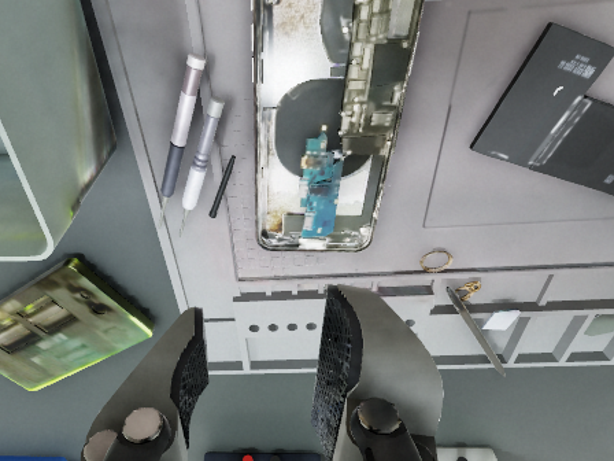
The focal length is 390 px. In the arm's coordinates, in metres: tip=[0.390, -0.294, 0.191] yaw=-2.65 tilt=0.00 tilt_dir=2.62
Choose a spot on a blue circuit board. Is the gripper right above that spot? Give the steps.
Blue circuit board: pixel (321, 201)
Spot straight below the gripper: (267, 176)
Offset right in the image ≈ 0.030 m
Offset up in the image ≈ -0.012 m
Image right, in the arm's axes = (cos(yaw), sin(yaw)) = (cos(-2.65), sin(-2.65)) = (-0.882, -0.472)
Image up, in the arm's axes = (-sin(yaw), cos(yaw)) = (0.472, -0.882)
Move = offset right × image right + offset up × image up = 0.030 × (-0.882, -0.472) + (-0.012) × (0.472, -0.882) = (-0.032, -0.004) m
New position = tip + move = (0.390, -0.294) + (-0.032, -0.004) = (0.358, -0.298) m
Length of the move = √((-0.032)² + (-0.004)²) = 0.032 m
Lined up (within 0.02 m)? 0.032 ≥ 0.02, so no
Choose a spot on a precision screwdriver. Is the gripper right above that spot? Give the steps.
Precision screwdriver: pixel (192, 195)
Spot straight below the gripper: (267, 176)
Offset right in the image ≈ -0.040 m
Offset up in the image ≈ -0.008 m
Image right, in the arm's axes = (cos(yaw), sin(yaw)) = (cos(-2.65), sin(-2.65)) = (-0.882, -0.472)
Image up, in the arm's axes = (-sin(yaw), cos(yaw)) = (0.472, -0.882)
Move = offset right × image right + offset up × image up = -0.040 × (-0.882, -0.472) + (-0.008) × (0.472, -0.882) = (0.032, 0.026) m
New position = tip + move = (0.390, -0.294) + (0.032, 0.026) = (0.422, -0.268) m
Length of the move = √(0.032² + 0.026²) = 0.041 m
Lined up (within 0.02 m)? 0.041 ≥ 0.02, so no
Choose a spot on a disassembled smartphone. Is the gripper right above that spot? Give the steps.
Disassembled smartphone: pixel (306, 6)
Spot straight below the gripper: (267, 176)
Offset right in the image ≈ 0.017 m
Offset up in the image ≈ 0.076 m
Image right, in the arm's axes = (cos(yaw), sin(yaw)) = (cos(-2.65), sin(-2.65)) = (-0.882, -0.472)
Image up, in the arm's axes = (-sin(yaw), cos(yaw)) = (0.472, -0.882)
Move = offset right × image right + offset up × image up = 0.017 × (-0.882, -0.472) + 0.076 × (0.472, -0.882) = (0.021, -0.075) m
New position = tip + move = (0.390, -0.294) + (0.021, -0.075) = (0.411, -0.369) m
Length of the move = √(0.021² + (-0.075)²) = 0.078 m
Lined up (within 0.02 m)? 0.078 ≥ 0.02, so no
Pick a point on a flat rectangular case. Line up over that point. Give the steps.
Flat rectangular case: pixel (45, 329)
Spot straight below the gripper: (267, 176)
Offset right in the image ≈ -0.162 m
Offset up in the image ≈ -0.116 m
Image right, in the arm's axes = (cos(yaw), sin(yaw)) = (cos(-2.65), sin(-2.65)) = (-0.882, -0.472)
Image up, in the arm's axes = (-sin(yaw), cos(yaw)) = (0.472, -0.882)
Move = offset right × image right + offset up × image up = -0.162 × (-0.882, -0.472) + (-0.116) × (0.472, -0.882) = (0.088, 0.179) m
New position = tip + move = (0.390, -0.294) + (0.088, 0.179) = (0.478, -0.115) m
Length of the move = √(0.088² + 0.179²) = 0.199 m
Lined up already (within 0.02 m)? 0.199 ≥ 0.02, so no
